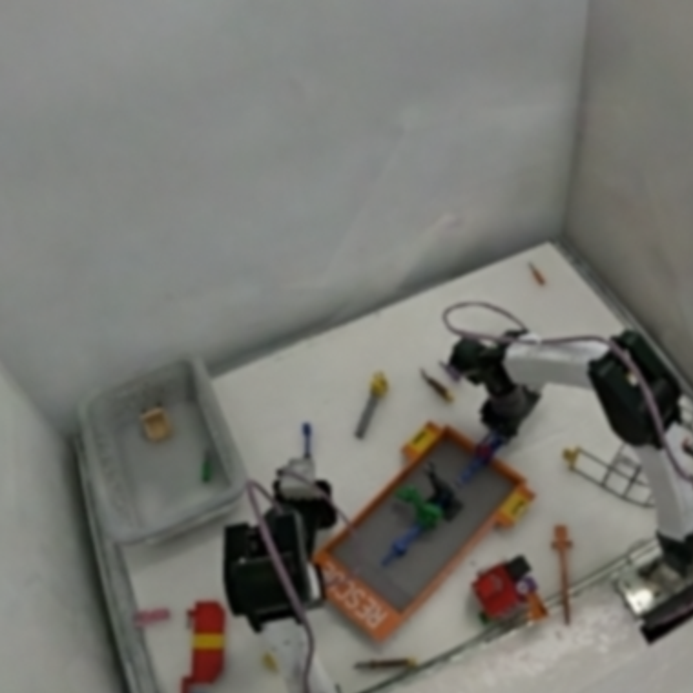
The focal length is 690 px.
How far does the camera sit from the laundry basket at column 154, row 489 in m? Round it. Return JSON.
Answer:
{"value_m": 1.27}
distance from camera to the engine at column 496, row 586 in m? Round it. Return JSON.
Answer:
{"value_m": 0.99}
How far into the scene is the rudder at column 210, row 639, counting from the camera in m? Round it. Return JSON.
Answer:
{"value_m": 1.07}
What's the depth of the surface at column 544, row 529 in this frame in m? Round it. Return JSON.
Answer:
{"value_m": 1.13}
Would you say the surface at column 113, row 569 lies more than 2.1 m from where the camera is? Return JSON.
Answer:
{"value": false}
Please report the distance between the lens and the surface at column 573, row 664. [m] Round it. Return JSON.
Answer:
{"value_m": 0.97}
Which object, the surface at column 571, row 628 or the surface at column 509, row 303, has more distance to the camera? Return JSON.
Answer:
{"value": "surface at column 509, row 303"}
